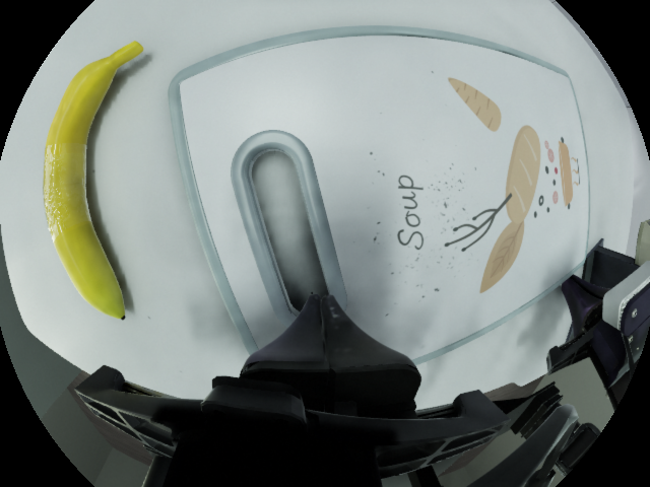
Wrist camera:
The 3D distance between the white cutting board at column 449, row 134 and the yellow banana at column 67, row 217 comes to 0.24 meters.
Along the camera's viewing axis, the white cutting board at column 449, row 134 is 0.11 meters out.
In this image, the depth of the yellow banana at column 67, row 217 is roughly 0.08 meters.
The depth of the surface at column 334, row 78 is 0.10 meters.
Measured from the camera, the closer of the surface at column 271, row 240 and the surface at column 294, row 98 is the surface at column 294, row 98.
